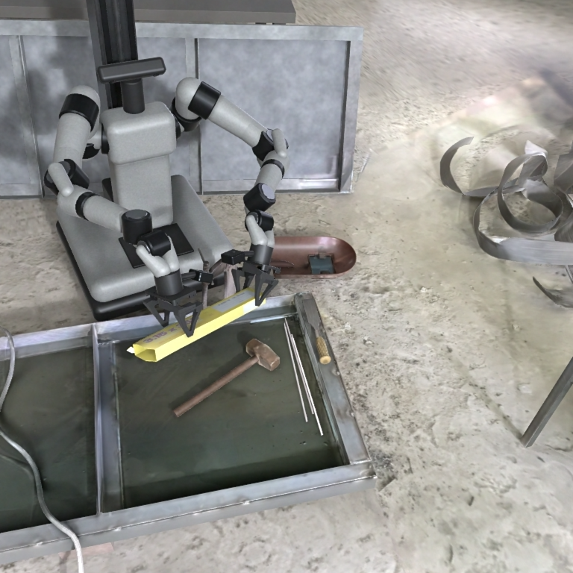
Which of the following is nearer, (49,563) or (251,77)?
(49,563)

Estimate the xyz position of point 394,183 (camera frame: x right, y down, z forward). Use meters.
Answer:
(0.463, -0.443, 2.727)

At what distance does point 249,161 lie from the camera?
255.5 cm

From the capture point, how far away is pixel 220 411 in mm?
1707

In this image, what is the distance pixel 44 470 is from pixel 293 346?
0.738m

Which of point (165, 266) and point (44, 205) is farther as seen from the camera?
point (44, 205)

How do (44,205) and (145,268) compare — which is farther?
(44,205)

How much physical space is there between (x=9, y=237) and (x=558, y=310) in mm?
1978

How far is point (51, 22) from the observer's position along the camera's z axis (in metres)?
2.181

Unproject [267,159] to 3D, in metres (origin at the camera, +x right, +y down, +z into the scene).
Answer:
(-0.051, -0.341, 1.705)

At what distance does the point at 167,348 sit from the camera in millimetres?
1356

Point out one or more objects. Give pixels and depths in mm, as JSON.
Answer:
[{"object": "wooden handled steel chisel", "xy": [312, 320], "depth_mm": 1860}, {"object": "grey coiled metal strap", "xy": [550, 252], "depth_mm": 2337}, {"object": "brown hammer", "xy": [263, 355], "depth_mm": 1785}, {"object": "yellow welding rod packet", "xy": [207, 321], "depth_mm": 1433}, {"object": "grey cable", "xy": [51, 518], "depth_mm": 1424}]

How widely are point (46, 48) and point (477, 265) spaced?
5.748 ft

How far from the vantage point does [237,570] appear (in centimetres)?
152.3

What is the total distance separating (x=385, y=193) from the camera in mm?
2667

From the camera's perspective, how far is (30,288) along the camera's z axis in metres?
2.120

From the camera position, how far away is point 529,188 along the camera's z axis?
2.679 m

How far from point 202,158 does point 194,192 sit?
0.323 meters
